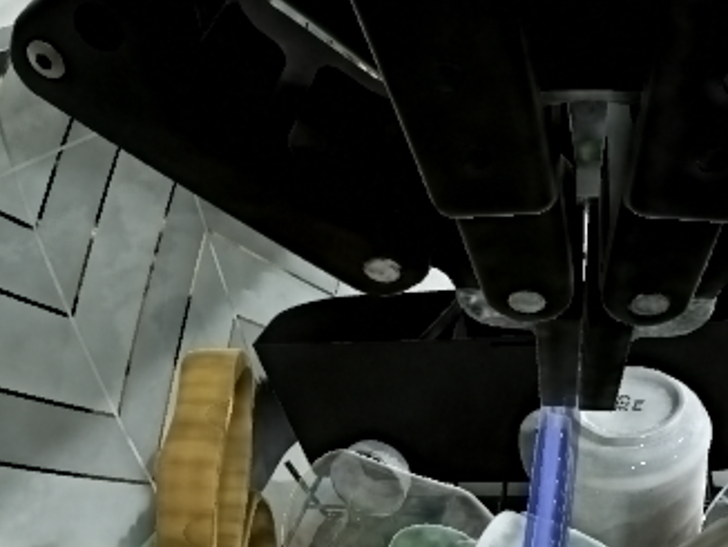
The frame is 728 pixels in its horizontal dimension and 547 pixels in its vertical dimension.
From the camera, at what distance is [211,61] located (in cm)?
8.1

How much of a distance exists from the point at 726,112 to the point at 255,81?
6.1 cm

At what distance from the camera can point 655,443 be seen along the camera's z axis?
0.235 metres

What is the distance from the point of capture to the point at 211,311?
511mm

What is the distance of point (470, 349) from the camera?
319 mm

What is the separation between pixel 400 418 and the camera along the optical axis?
35.7 cm

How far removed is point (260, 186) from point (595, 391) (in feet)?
0.223

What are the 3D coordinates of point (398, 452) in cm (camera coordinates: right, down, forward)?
(2.0, 10.5, 35.9)

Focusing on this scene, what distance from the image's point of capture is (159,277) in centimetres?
46.1

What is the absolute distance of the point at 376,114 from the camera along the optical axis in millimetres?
88

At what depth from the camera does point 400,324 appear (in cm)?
39.0

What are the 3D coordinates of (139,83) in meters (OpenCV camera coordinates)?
(-0.024, -0.019, 0.060)

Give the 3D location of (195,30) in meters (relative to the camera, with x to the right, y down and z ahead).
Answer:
(-0.019, -0.026, 0.064)

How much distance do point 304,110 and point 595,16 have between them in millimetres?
49

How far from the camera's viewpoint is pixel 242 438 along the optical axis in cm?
28.3
